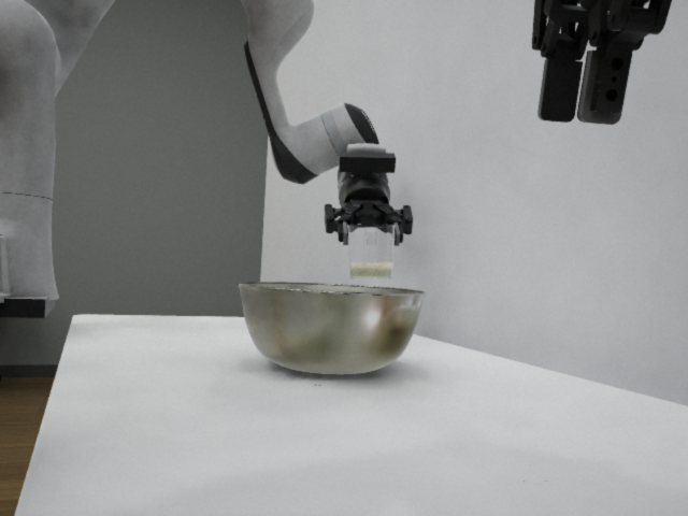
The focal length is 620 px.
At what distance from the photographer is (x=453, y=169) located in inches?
40.72

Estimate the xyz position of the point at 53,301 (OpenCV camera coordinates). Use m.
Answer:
(-0.430, 0.064, 0.921)

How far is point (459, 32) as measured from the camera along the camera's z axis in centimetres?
103.8

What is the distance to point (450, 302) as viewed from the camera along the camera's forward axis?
1019 millimetres

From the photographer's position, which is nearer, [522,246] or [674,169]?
[674,169]

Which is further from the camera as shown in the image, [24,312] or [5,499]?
[5,499]

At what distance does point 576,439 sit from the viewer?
0.459 m

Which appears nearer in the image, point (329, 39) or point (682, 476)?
point (682, 476)

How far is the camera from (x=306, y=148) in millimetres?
1064

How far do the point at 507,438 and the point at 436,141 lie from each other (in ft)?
2.360

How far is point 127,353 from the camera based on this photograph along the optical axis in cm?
74.0

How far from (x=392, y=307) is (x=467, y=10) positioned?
0.617 meters

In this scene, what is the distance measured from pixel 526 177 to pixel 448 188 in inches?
7.80

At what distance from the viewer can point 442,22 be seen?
1092 millimetres

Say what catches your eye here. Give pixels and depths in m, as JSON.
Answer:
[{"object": "clear plastic container", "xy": [380, 257], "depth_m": 0.890}, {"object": "silver metal container", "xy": [374, 326], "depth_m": 0.627}]

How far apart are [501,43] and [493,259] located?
32.3 cm

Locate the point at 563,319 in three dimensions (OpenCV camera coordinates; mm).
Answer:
(275, 77, 779)

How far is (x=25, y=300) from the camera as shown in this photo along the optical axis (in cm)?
79.0
